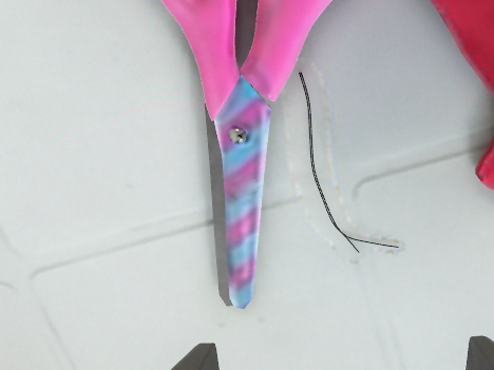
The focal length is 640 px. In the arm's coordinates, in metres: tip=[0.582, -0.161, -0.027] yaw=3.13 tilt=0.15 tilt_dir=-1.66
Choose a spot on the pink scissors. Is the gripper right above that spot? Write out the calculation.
Pink scissors: at (226, 133)
Going straight down, the gripper lands at: (334, 226)
Gap right in the image ≈ -0.026 m
Gap up in the image ≈ 0.028 m
Image right, in the arm's axes = (cos(yaw), sin(yaw)) = (cos(3.13), sin(3.13)) = (-1.000, 0.012)
Image up, in the arm's axes = (-sin(yaw), cos(yaw)) = (-0.012, -1.000)
Move = gap right × image right + gap up × image up = -0.026 × (-1.000, 0.012) + 0.028 × (-0.012, -1.000) = (0.026, -0.028) m
New position = tip + move = (0.582, -0.161) + (0.026, -0.028) = (0.608, -0.189) m
Distance to move = √(0.026² + (-0.028)²) = 0.038 m
Lined up (within 0.02 m)? 0.038 ≥ 0.02, so no
